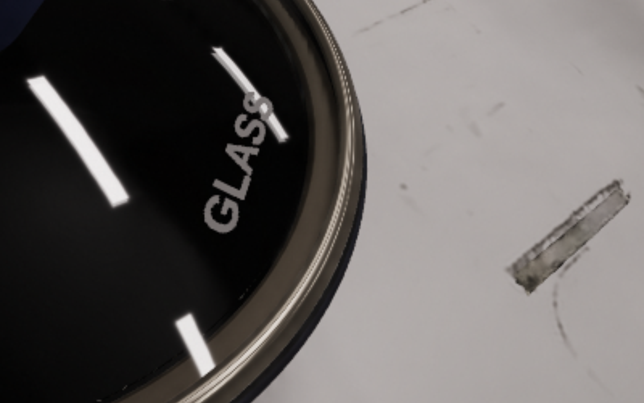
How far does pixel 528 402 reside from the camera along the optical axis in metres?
0.219

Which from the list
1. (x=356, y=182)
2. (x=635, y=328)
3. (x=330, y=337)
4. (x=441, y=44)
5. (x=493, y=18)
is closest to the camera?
(x=356, y=182)

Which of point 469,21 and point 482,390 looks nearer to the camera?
point 482,390

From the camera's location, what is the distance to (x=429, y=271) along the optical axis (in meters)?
0.237

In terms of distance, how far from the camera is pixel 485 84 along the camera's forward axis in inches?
11.96

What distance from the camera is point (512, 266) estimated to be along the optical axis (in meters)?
0.249

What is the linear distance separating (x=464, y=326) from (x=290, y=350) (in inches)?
5.12

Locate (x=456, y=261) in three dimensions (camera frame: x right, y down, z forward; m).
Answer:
(0.053, 0.024, 0.243)

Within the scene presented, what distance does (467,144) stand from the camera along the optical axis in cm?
27.9

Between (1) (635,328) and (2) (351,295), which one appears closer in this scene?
(2) (351,295)

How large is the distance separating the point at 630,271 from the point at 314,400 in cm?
15.4

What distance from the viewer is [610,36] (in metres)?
0.355

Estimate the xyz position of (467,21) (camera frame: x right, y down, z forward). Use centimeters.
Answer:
(7.7, -9.5, 32.7)

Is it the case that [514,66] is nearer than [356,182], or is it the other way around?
[356,182]

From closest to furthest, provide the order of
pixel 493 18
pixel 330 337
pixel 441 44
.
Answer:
pixel 330 337
pixel 441 44
pixel 493 18

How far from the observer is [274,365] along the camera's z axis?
0.111 meters

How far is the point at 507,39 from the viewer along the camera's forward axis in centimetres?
32.8

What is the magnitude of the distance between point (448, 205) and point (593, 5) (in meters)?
0.193

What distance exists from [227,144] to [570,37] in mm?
285

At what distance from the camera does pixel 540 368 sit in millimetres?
228

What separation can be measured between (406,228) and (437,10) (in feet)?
0.457

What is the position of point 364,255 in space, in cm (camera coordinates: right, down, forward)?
(1.6, 2.1, 23.3)

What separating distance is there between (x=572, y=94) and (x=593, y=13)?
7.6 cm
